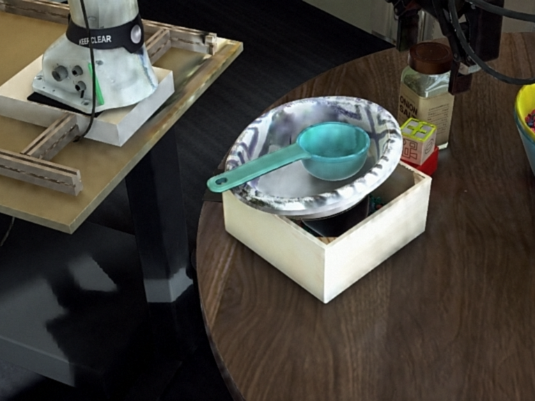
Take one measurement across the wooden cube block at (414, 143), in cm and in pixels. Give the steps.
Actual span ≈ 4.1 cm
Edge pixels: (409, 161), (422, 121)
Apparent span = √((422 − 409)² + (161 − 121)²) = 42 px
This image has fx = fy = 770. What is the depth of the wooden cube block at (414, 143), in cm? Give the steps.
Depth = focal length × actual span ÷ apparent span = 770 × 4.1 ÷ 42 = 75.2 cm
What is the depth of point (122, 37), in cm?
126.1
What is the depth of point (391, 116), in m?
0.659
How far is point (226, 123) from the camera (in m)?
2.700
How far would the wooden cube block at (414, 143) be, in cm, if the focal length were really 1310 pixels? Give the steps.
Depth = focal length × actual span ÷ apparent span = 1310 × 4.1 ÷ 42 = 127.9 cm
